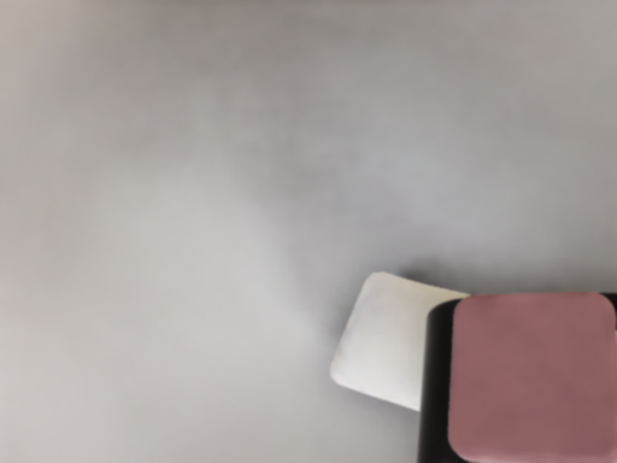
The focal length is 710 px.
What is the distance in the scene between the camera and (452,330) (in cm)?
9.9

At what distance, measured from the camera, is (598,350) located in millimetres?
87

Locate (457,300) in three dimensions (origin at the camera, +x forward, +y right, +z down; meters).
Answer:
(0.101, 0.021, 0.010)

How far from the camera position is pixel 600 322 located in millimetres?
88

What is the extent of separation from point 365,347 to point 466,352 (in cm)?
3.2

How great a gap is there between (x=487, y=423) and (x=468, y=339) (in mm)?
11

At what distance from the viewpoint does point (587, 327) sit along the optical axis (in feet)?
0.290

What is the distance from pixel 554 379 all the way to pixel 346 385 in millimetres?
47

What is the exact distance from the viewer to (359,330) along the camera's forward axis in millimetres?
123

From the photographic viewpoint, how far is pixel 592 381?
3.36 inches

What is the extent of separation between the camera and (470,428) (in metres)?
0.088

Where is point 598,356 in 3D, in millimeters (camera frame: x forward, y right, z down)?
(86, 35, 15)

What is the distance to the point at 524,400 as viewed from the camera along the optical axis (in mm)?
87

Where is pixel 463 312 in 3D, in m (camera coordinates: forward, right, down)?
(0.096, 0.021, 0.011)

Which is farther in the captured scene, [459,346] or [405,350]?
[405,350]

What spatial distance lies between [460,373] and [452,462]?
0.45 inches

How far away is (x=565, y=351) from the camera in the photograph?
0.088 metres

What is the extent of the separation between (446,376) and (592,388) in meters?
0.019

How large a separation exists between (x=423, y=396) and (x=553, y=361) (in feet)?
0.064

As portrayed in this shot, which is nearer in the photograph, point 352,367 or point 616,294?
point 616,294
